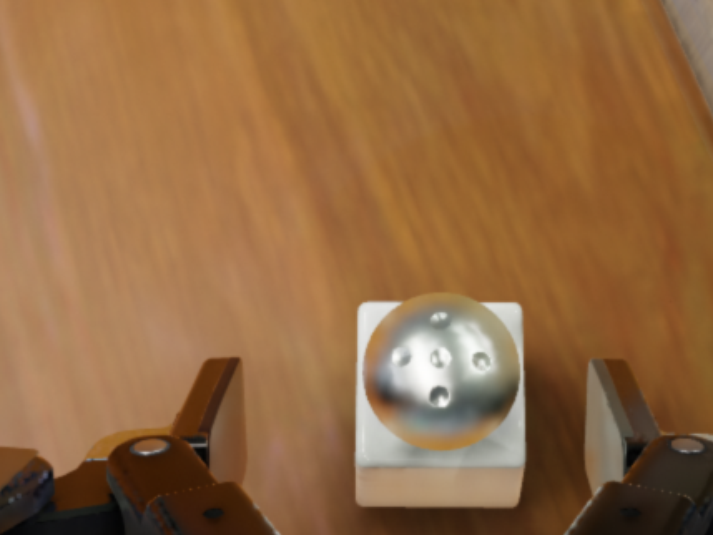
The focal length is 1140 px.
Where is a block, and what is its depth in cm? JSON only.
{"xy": [422, 392], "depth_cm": 17.4}
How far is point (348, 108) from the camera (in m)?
0.27
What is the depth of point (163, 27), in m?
0.28
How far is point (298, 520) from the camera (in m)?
0.25
